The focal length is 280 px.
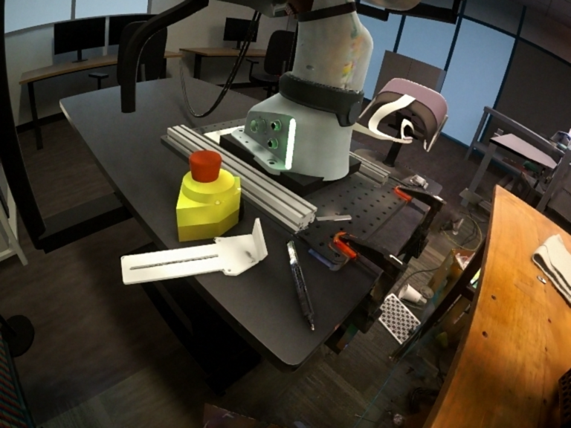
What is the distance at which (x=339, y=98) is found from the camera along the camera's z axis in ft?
1.175

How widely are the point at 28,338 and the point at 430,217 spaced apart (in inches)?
59.91

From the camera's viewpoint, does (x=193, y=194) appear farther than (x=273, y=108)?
No

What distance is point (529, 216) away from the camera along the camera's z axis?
57.0 cm

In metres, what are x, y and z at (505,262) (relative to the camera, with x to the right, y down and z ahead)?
(0.383, 0.085, 0.385)

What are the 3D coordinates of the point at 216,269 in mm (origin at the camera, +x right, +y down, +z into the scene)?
(-78, 63, 312)

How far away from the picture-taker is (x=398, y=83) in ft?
1.867

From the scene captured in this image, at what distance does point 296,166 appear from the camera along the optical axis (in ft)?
1.360

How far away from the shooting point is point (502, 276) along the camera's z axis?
1.161 ft

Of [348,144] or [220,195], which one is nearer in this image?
[220,195]

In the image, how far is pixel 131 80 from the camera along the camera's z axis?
1.064ft

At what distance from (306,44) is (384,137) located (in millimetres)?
244

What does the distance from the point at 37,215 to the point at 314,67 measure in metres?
0.452

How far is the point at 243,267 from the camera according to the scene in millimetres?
321

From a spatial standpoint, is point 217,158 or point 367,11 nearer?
point 217,158

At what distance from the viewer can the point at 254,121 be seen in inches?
17.34

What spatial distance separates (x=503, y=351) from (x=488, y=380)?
56 mm
